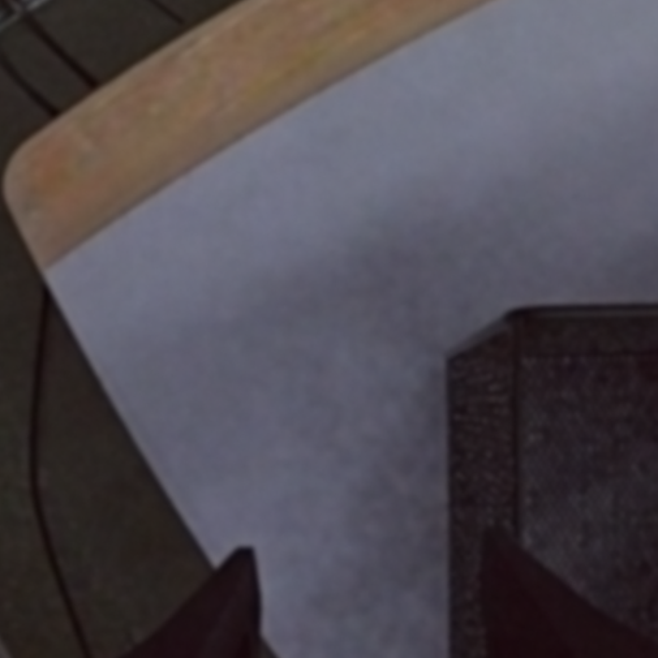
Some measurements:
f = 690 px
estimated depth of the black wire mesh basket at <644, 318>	15 cm
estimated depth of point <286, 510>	30 cm
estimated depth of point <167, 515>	91 cm
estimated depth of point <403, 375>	31 cm
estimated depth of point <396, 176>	32 cm
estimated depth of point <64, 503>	92 cm
